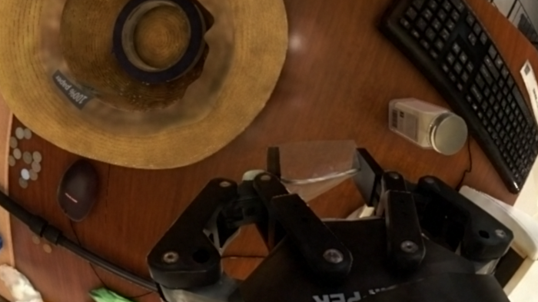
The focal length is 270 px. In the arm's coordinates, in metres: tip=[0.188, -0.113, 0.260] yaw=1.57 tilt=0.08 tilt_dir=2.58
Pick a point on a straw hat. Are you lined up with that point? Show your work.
Straw hat: at (95, 118)
Spot straight below the gripper: (284, 110)
Gap right in the picture ≈ -0.183 m
Gap up in the picture ≈ 0.016 m (measured parallel to the ground, though from here the point appears below the landing spot)
Picture right, in the arm's axes = (cos(yaw), sin(yaw)) = (cos(1.57), sin(1.57)) = (0.001, 1.000)
Picture up, in the arm's axes = (-sin(yaw), cos(yaw)) = (-1.000, 0.001)
Move = gap right × picture right + gap up × picture up = -0.183 × (0.001, 1.000) + 0.016 × (-1.000, 0.001) = (-0.016, -0.183) m
Target = tip + move = (0.188, -0.113) + (-0.016, -0.183) = (0.172, -0.296) m
Distance to move = √((-0.016)² + (-0.183)²) = 0.184 m
Lined up (within 0.02 m)? 0.184 ≥ 0.02, so no
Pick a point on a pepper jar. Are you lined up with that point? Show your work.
Pepper jar: at (410, 112)
Spot straight below the gripper: (284, 110)
Gap right in the picture ≈ 0.138 m
Gap up in the picture ≈ 0.011 m
Picture right, in the arm's axes = (cos(yaw), sin(yaw)) = (cos(1.57), sin(1.57)) = (0.001, 1.000)
Picture up, in the arm's axes = (-sin(yaw), cos(yaw)) = (-1.000, 0.001)
Move = gap right × picture right + gap up × picture up = 0.138 × (0.001, 1.000) + 0.011 × (-1.000, 0.001) = (-0.011, 0.138) m
Target = tip + move = (0.188, -0.113) + (-0.011, 0.138) = (0.177, 0.025) m
Distance to move = √((-0.011)² + 0.138²) = 0.138 m
Lined up (within 0.02 m)? 0.138 ≥ 0.02, so no
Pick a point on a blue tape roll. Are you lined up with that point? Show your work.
Blue tape roll: at (129, 59)
Spot straight below the gripper: (284, 110)
Gap right in the picture ≈ -0.178 m
Gap up in the picture ≈ 0.066 m
Picture right, in the arm's axes = (cos(yaw), sin(yaw)) = (cos(1.57), sin(1.57)) = (0.001, 1.000)
Picture up, in the arm's axes = (-sin(yaw), cos(yaw)) = (-1.000, 0.001)
Move = gap right × picture right + gap up × picture up = -0.178 × (0.001, 1.000) + 0.066 × (-1.000, 0.001) = (-0.066, -0.178) m
Target = tip + move = (0.188, -0.113) + (-0.066, -0.178) = (0.122, -0.291) m
Distance to move = √((-0.066)² + (-0.178)²) = 0.190 m
Lined up (within 0.02 m)? 0.190 ≥ 0.02, so no
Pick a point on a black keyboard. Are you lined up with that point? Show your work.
Black keyboard: at (420, 8)
Spot straight below the gripper: (284, 110)
Gap right in the picture ≈ 0.166 m
Gap up in the picture ≈ 0.140 m
Picture right, in the arm's axes = (cos(yaw), sin(yaw)) = (cos(1.57), sin(1.57)) = (0.001, 1.000)
Picture up, in the arm's axes = (-sin(yaw), cos(yaw)) = (-1.000, 0.001)
Move = gap right × picture right + gap up × picture up = 0.166 × (0.001, 1.000) + 0.140 × (-1.000, 0.001) = (-0.140, 0.166) m
Target = tip + move = (0.188, -0.113) + (-0.140, 0.166) = (0.048, 0.053) m
Distance to move = √((-0.140)² + 0.166²) = 0.217 m
Lined up (within 0.02 m)? 0.217 ≥ 0.02, so no
